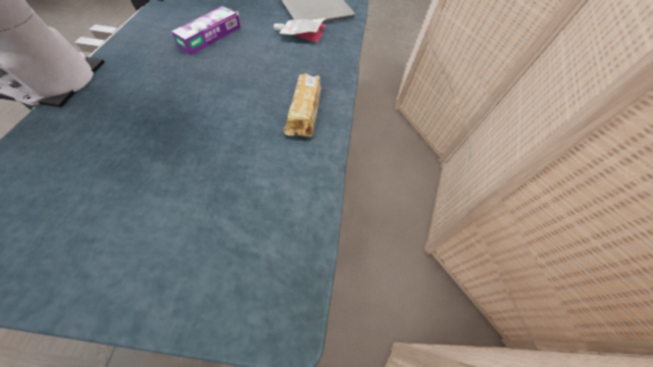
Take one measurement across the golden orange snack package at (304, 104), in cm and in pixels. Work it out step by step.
Physical size ≈ 5.9 cm
Opposite edges: (292, 102), (317, 108)
Size in pixels = √((317 - 292)² + (108 - 102)²) = 26 px
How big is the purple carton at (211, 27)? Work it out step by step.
Physical size ≈ 19.9 cm
Opposite edges: (177, 45), (238, 14)
Size in pixels = √((238 - 177)² + (45 - 14)²) = 68 px
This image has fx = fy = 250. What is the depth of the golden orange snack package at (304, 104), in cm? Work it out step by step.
Depth = focal length · physical size / size in pixels = 250 · 5.9 / 26 = 56.7 cm
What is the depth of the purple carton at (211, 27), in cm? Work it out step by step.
Depth = focal length · physical size / size in pixels = 250 · 19.9 / 68 = 73.2 cm
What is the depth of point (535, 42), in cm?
87.6
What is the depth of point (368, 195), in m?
1.36
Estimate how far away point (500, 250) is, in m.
0.86
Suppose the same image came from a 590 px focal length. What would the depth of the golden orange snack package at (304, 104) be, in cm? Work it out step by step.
Depth = focal length · physical size / size in pixels = 590 · 5.9 / 26 = 133.9 cm
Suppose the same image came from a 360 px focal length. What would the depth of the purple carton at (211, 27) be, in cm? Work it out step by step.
Depth = focal length · physical size / size in pixels = 360 · 19.9 / 68 = 105.4 cm
